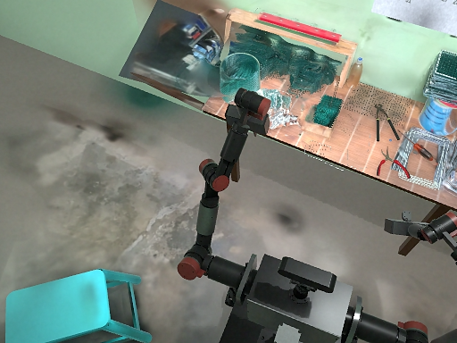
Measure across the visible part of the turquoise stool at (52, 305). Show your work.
True size ≈ 62.0 cm
Endpoints: (6, 305), (135, 305)
Size in pixels = 135 − 6 = 129 px
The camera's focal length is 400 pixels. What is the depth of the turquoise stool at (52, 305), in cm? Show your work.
Depth = focal length × true size / size in pixels = 400 × 62.0 / 129 = 192.2 cm
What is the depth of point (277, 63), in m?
2.139
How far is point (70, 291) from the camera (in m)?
1.920
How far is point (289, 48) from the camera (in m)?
2.190
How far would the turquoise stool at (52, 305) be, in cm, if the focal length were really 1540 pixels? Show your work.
Depth = focal length × true size / size in pixels = 1540 × 62.0 / 129 = 740.2 cm
